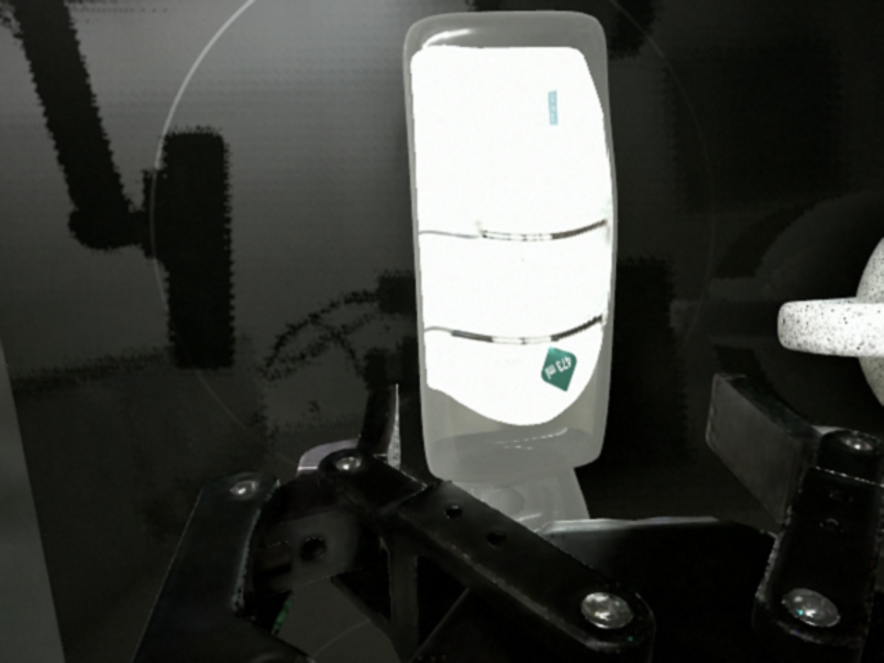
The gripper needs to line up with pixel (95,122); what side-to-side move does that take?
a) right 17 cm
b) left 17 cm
b
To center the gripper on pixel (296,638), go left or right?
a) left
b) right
a
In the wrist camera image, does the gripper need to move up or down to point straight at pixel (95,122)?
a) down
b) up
b
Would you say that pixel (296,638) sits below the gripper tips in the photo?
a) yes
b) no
a
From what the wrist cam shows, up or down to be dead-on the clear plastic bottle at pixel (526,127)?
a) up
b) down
a
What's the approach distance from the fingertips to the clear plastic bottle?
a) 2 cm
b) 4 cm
b
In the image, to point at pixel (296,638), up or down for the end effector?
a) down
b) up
a
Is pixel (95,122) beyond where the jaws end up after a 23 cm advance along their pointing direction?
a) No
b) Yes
a
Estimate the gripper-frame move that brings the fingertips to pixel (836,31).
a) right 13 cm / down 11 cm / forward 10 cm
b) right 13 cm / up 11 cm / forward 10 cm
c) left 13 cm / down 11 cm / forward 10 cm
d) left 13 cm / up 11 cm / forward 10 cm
b
